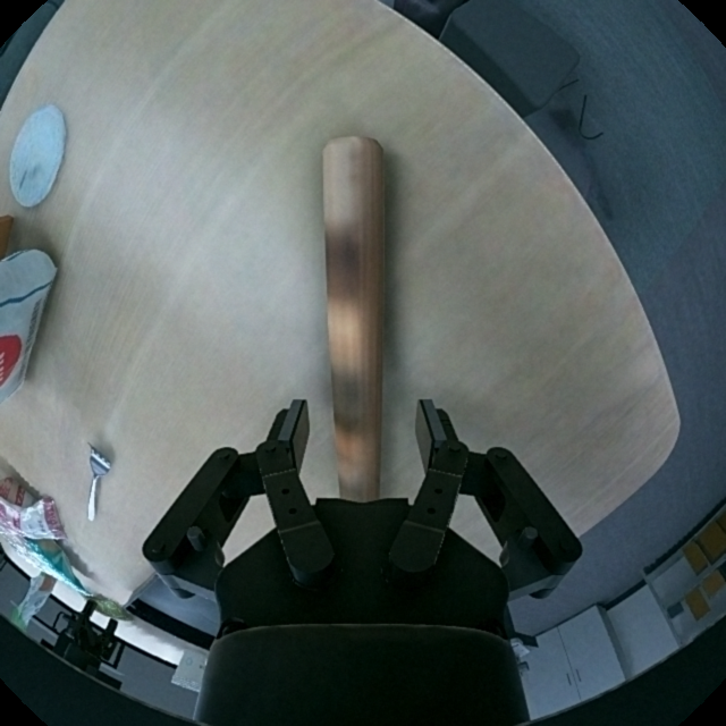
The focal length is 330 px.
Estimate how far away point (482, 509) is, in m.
0.12
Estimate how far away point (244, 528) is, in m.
0.25
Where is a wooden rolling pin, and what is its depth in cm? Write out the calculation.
Pixel: (352, 377)
Edge pixels: (328, 319), (383, 319)
Size in the image = 383 - 328 = 55 px
Physical size ≈ 2.6 cm
Distance from the camera = focal length × physical size / size in the image = 330 × 2.6 / 55 = 15.6 cm
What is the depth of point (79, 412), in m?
0.20
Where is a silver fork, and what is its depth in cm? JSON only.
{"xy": [100, 465], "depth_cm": 22.4}
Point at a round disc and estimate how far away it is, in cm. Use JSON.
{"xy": [44, 177], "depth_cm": 12.4}
